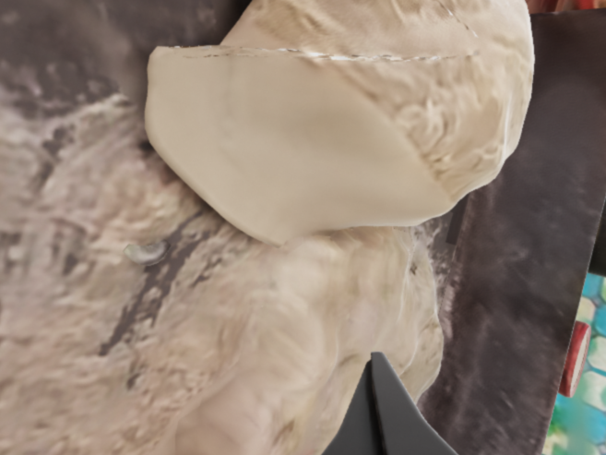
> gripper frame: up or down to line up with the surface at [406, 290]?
down
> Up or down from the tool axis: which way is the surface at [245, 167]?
up
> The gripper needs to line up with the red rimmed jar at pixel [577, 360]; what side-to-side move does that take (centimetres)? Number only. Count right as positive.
21.2
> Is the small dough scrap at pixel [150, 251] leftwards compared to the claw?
yes
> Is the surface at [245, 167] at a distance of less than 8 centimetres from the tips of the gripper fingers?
no
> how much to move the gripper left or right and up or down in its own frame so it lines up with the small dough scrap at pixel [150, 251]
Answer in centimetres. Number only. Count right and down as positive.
[-9.9, 1.0]
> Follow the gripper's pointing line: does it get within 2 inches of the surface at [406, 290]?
no
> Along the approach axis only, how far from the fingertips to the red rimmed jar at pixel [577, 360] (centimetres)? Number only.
25.3
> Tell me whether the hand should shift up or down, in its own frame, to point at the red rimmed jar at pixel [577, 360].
down
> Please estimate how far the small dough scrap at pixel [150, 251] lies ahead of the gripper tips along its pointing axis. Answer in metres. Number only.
0.082
